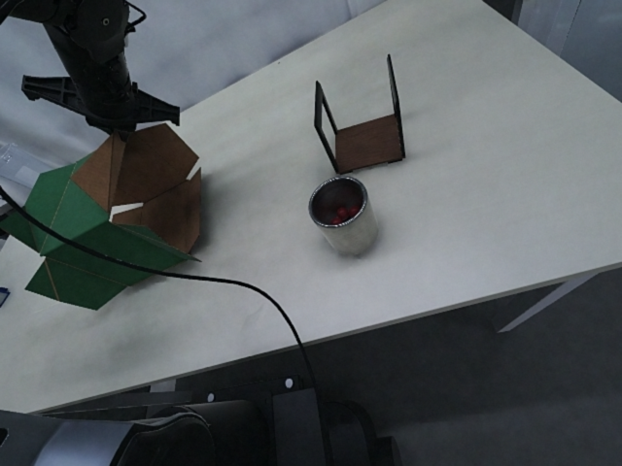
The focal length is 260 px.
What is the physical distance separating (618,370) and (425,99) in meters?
0.933

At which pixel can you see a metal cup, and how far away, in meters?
[347,237], 0.308 meters

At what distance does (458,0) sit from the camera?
20.44 inches

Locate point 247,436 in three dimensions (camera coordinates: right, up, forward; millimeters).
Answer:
(-53, -171, 222)

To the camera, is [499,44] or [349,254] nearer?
[349,254]

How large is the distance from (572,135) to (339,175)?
291 millimetres

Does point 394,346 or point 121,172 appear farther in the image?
point 394,346

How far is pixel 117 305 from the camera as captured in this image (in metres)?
0.485

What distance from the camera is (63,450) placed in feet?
0.394

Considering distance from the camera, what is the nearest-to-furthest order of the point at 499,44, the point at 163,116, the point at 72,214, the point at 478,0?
the point at 163,116 → the point at 72,214 → the point at 499,44 → the point at 478,0

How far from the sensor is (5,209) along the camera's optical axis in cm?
101.9

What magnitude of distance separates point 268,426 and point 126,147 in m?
0.516

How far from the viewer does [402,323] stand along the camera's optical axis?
979mm

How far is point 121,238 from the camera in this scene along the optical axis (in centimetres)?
38.7

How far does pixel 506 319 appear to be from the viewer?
729 mm

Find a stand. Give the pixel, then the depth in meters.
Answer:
(353, 154), 0.425 meters

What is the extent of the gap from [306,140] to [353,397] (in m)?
0.883

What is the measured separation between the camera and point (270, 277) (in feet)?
1.272

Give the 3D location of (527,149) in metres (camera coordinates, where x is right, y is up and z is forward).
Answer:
(0.271, 0.105, 0.332)
